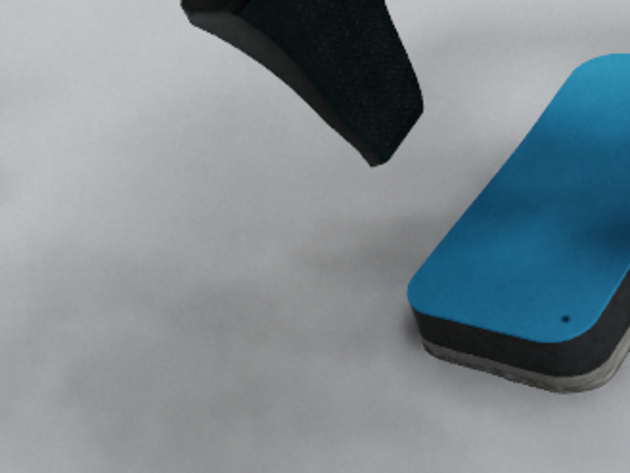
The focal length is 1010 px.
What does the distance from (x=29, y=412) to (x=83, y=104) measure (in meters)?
0.200

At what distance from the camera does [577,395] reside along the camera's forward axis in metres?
0.237

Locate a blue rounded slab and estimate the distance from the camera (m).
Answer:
(607, 198), 0.257 m

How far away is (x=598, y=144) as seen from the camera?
0.275m

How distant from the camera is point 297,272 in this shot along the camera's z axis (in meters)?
0.307

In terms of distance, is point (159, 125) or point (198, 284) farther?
point (159, 125)

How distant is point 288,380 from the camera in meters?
0.273

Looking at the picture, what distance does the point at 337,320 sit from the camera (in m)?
0.284

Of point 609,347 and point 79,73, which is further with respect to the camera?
point 79,73

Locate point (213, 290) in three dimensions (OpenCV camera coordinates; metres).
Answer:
(-0.032, 0.017, 0.316)

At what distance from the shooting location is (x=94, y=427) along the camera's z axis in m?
0.286

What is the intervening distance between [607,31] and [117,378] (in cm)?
19.6

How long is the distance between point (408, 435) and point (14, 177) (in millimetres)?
253

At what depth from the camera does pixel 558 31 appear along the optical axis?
35.9 cm

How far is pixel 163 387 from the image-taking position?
289 millimetres

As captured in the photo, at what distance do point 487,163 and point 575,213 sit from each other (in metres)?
0.061

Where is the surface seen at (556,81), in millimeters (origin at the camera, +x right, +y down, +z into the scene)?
(77, -50, 336)

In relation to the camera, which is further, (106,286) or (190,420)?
(106,286)
